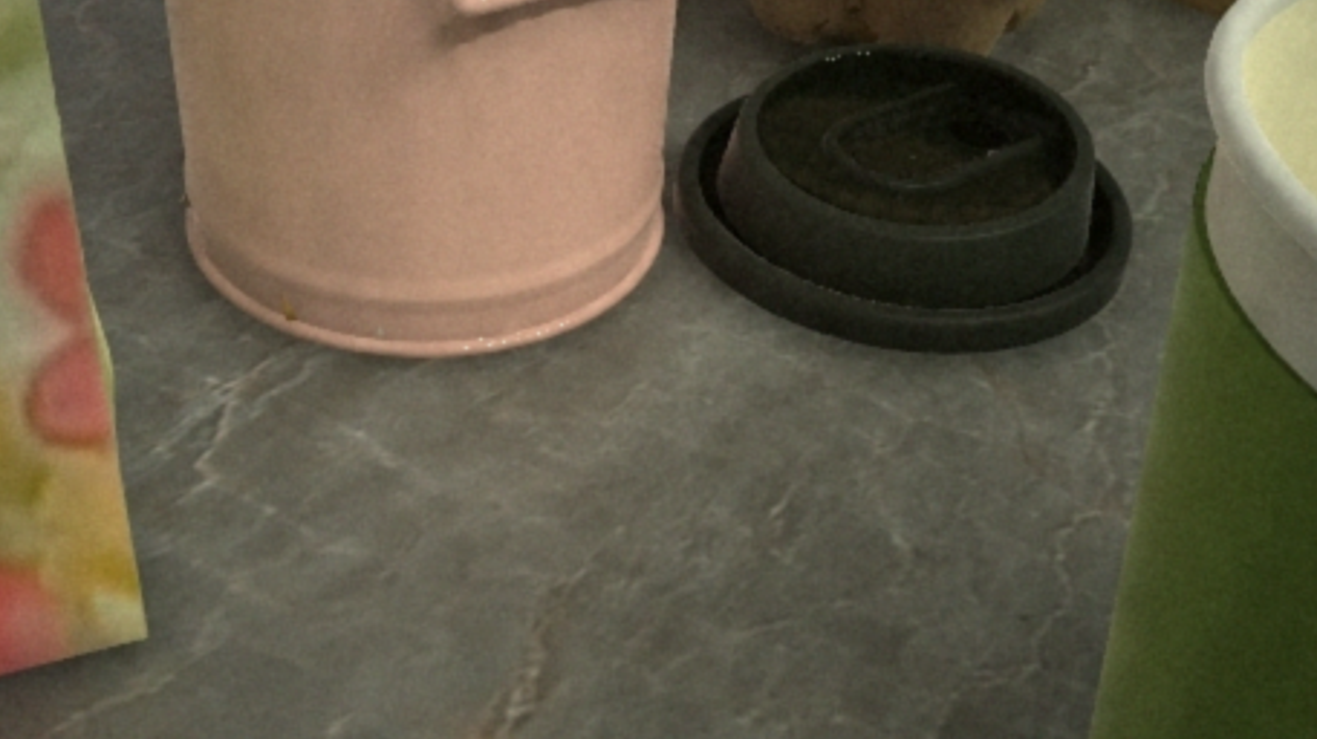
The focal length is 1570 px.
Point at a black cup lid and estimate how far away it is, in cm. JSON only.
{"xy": [841, 203], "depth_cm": 29.0}
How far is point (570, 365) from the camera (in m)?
0.28
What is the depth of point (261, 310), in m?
0.28
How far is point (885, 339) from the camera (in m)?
0.28
